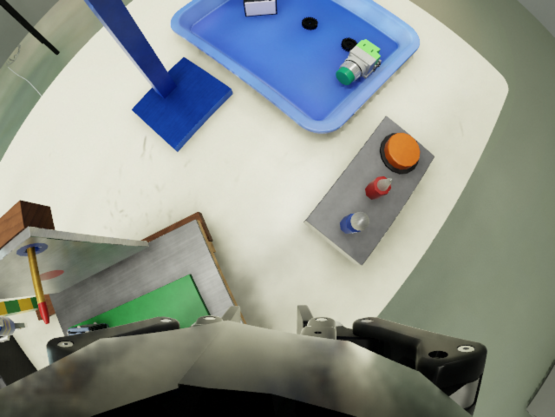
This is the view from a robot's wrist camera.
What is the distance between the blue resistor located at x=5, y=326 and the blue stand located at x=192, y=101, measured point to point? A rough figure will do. About 30 cm
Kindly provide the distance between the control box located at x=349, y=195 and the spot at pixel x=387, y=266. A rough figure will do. About 9 cm
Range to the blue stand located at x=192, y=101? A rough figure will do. About 30 cm
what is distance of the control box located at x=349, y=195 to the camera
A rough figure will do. About 26 cm
